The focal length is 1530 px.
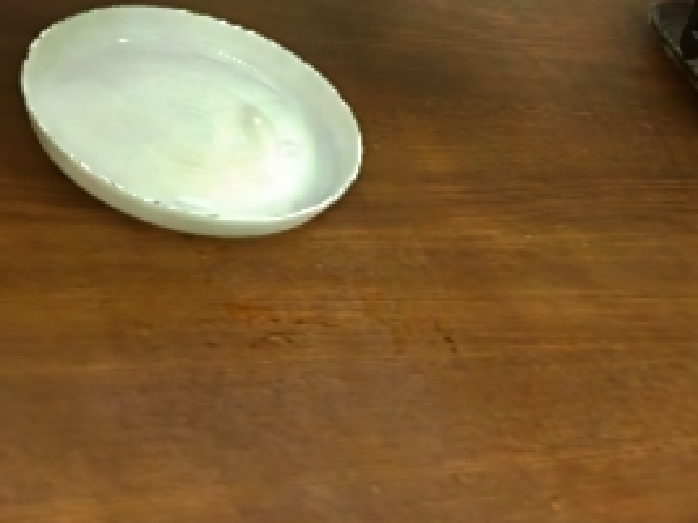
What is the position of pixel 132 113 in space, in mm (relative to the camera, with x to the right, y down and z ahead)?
(-116, -79, 816)

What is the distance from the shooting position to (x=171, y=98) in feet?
2.753

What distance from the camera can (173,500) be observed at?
0.631 m

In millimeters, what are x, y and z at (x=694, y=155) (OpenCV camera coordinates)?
(222, -68, 984)

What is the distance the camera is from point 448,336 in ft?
2.517

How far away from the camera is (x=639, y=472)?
73.6 centimetres

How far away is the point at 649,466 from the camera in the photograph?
0.741 m

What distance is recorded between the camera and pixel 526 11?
1.063 metres

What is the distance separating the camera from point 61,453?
2.070ft

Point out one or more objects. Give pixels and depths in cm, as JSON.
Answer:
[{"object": "white plate", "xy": [267, 134], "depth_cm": 84.2}]

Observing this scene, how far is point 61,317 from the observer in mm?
690
